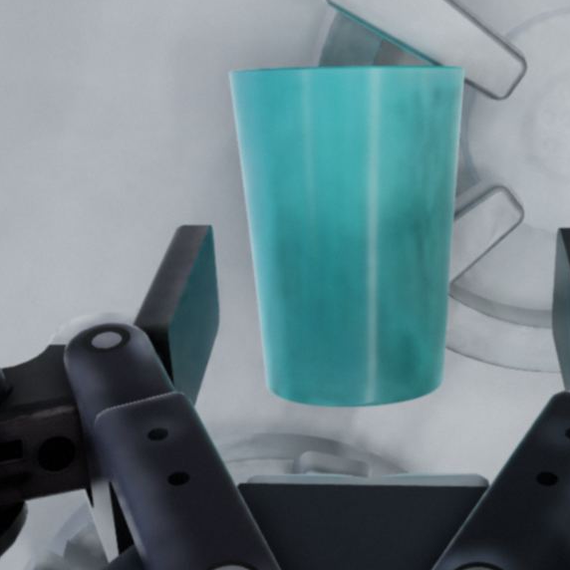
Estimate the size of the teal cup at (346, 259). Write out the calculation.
Real size: about 6.7 cm
Edge pixels: (346, 65), (346, 407)
Size in pixels = 407 - 65 = 342 px
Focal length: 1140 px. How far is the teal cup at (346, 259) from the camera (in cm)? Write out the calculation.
Depth = focal length * real size / size in pixels = 1140 * 6.7 / 342 = 22.3 cm
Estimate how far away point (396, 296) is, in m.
0.224
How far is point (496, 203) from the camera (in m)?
0.264
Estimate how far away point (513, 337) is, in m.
0.289
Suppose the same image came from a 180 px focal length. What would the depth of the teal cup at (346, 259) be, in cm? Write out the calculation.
Depth = focal length * real size / size in pixels = 180 * 6.7 / 342 = 3.5 cm
